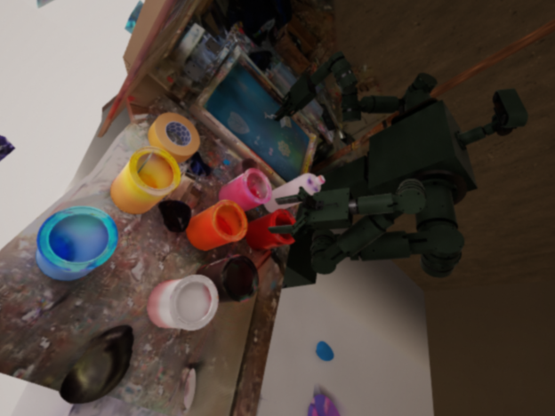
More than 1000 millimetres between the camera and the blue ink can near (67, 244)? no
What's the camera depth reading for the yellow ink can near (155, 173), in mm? 628 millimetres
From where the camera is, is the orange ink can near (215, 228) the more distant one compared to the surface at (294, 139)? no
